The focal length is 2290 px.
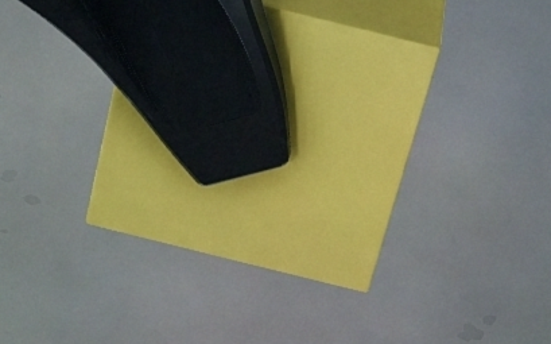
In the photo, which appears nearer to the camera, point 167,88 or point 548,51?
point 167,88

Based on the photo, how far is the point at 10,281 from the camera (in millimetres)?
548

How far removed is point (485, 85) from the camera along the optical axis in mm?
614

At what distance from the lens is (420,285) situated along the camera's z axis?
1.811 feet

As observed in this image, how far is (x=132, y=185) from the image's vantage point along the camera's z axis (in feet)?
1.502

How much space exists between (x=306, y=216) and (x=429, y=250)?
11.0cm

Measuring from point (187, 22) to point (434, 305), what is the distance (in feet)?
0.466

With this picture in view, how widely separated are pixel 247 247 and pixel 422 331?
0.295 feet

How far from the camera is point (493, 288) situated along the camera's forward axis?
0.552m

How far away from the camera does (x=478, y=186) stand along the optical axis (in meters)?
0.581

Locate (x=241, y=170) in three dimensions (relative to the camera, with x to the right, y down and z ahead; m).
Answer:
(-0.007, 0.000, 0.447)

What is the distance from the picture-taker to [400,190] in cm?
57.9

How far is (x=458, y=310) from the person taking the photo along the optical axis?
1.790 feet

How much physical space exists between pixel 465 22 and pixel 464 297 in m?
0.113

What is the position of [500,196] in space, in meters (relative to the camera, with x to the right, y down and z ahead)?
(0.057, 0.006, 0.579)

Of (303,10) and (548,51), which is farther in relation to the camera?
(548,51)

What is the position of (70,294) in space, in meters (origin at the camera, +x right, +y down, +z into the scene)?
(-0.049, 0.029, 0.545)

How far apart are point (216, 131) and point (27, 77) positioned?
0.582 feet

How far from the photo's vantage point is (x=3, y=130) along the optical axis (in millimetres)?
593

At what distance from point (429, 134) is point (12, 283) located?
4.74 inches

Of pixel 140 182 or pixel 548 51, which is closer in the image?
pixel 140 182
